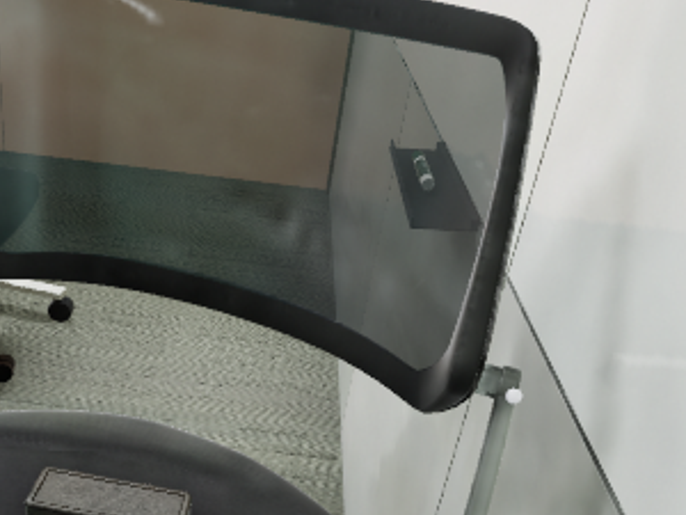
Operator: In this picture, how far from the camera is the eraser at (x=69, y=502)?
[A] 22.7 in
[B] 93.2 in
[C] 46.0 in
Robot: [A] 22.7 in
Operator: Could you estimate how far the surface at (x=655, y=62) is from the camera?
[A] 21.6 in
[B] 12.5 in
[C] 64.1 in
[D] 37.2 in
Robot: [A] 21.6 in
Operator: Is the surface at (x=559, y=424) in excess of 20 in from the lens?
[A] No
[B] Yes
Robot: [B] Yes
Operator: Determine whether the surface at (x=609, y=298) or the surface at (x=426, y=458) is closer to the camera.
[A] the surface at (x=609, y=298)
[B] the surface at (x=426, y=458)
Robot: [A] the surface at (x=609, y=298)
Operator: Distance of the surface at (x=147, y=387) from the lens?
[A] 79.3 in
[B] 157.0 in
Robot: [A] 79.3 in
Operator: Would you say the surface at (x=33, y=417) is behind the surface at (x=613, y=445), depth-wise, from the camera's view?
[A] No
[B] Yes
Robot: [B] Yes
